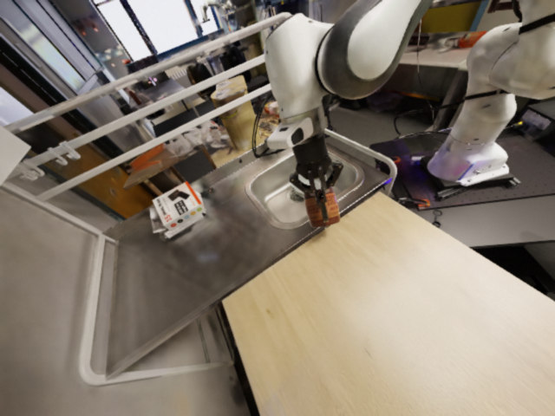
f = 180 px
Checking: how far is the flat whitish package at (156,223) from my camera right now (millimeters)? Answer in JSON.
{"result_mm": 764}

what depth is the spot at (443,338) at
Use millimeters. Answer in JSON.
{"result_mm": 386}

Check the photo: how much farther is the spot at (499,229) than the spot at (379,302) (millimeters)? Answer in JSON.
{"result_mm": 113}

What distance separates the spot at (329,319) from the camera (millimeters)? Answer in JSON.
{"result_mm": 453}

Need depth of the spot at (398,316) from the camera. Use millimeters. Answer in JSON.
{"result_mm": 425}

